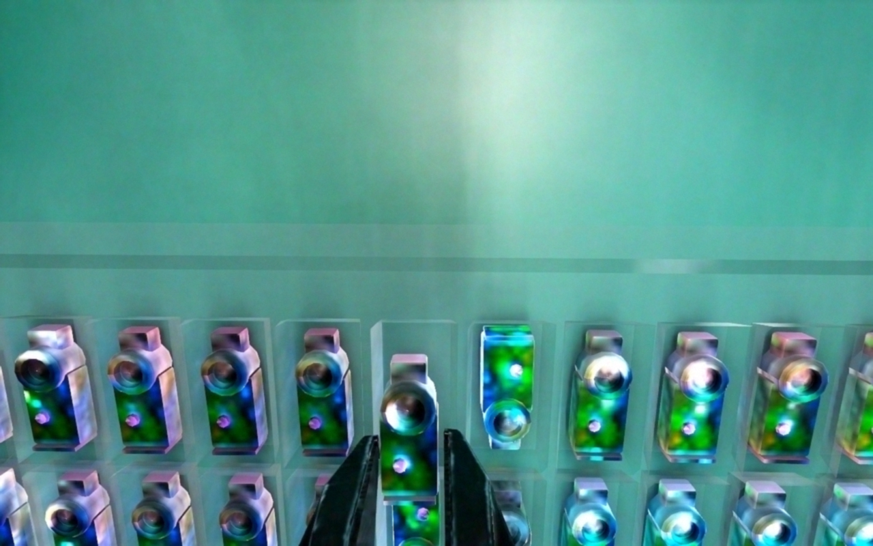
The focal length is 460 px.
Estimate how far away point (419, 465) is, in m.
0.102
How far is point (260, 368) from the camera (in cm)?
12.3
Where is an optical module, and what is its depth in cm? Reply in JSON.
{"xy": [417, 475], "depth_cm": 10.3}
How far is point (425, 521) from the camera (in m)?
0.125
